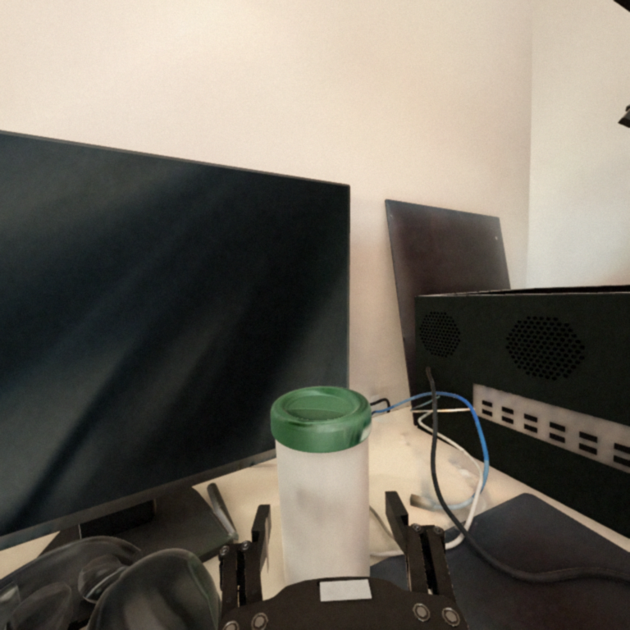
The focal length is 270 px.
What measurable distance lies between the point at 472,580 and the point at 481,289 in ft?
1.711

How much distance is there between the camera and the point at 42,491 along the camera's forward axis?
0.216 metres

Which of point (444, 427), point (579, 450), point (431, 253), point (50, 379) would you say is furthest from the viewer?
point (431, 253)

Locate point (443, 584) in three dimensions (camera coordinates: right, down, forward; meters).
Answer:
(0.054, 0.113, 0.114)

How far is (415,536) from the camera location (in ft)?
0.451

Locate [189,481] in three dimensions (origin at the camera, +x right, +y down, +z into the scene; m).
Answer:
(-0.123, 0.163, 0.267)

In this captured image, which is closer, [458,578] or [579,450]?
[458,578]

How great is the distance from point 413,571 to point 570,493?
282 millimetres

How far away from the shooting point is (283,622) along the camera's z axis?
10.0 centimetres

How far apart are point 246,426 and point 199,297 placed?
0.143 m

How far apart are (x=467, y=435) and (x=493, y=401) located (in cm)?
7.0

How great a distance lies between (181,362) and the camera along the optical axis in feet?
0.832

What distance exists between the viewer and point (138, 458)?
0.245m

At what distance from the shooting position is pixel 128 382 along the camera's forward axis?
23.6 centimetres

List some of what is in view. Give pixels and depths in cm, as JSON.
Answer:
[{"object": "white cable", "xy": [472, 511], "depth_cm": 26.5}, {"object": "black cable", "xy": [586, 572], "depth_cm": 21.3}, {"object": "blue network cable", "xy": [481, 435], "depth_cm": 31.6}]

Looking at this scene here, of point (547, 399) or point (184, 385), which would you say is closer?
point (184, 385)

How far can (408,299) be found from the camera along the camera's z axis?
1.632 feet

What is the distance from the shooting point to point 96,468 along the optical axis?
231mm
